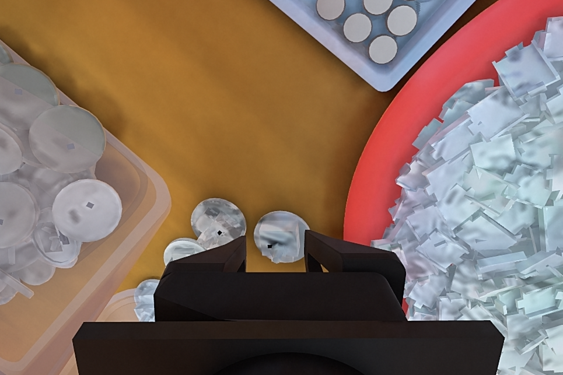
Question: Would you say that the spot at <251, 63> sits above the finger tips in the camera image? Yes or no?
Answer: yes

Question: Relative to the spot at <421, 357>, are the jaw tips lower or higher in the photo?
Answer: higher

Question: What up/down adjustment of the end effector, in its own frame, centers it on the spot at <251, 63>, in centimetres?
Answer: 9.2 cm up

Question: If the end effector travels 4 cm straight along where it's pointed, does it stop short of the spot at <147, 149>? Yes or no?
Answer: no

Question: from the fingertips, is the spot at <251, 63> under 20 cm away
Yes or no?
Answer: yes

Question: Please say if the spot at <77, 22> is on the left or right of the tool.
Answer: left

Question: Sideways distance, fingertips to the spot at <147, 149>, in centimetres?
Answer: 7.0 cm left

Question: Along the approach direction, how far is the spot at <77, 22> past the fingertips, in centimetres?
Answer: roughly 2.1 cm

